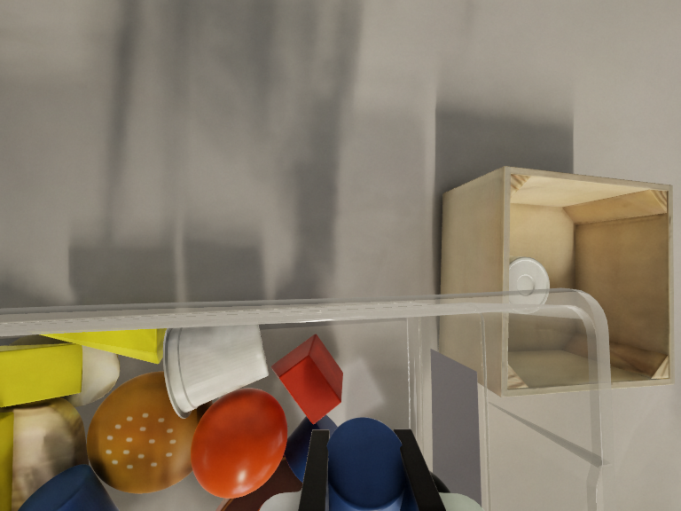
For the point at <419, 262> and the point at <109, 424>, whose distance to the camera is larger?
The point at <419, 262>
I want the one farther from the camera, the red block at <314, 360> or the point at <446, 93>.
The point at <446, 93>
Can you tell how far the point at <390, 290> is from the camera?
0.204 metres
